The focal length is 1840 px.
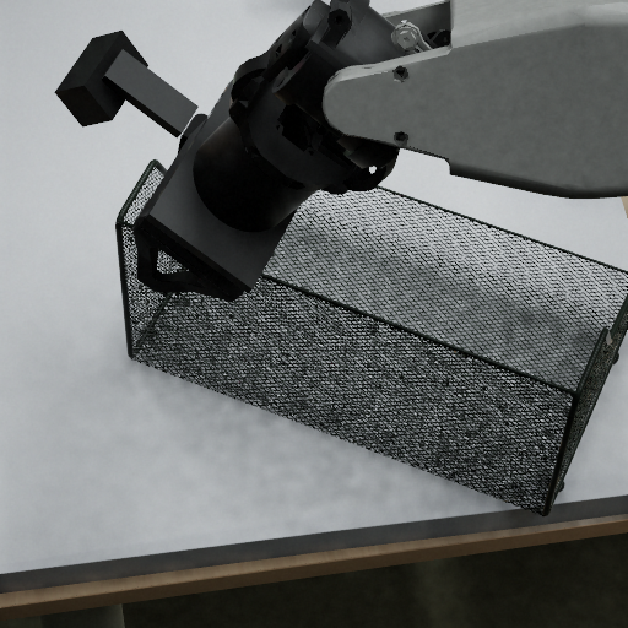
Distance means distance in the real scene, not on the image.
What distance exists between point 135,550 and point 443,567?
2.405 ft

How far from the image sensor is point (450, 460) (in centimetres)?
118.3

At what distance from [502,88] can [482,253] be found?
0.478m

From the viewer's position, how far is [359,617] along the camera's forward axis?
179.0 centimetres

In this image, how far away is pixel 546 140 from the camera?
2.682 feet

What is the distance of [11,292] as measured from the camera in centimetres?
125.3

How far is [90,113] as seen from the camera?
3.042 ft

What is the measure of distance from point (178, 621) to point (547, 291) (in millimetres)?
673

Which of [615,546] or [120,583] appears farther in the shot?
[615,546]

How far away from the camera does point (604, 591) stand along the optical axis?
5.948ft

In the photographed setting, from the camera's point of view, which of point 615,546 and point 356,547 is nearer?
point 356,547

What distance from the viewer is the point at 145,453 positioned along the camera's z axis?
1181 millimetres

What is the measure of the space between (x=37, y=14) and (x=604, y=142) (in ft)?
2.291

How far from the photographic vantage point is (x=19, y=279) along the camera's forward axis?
125.9cm

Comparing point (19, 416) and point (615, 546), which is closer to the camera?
point (19, 416)

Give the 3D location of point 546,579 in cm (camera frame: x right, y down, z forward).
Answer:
(23.0, 26.2, 181.9)

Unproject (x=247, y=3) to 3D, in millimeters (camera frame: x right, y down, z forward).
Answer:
(-52, -240, 1419)
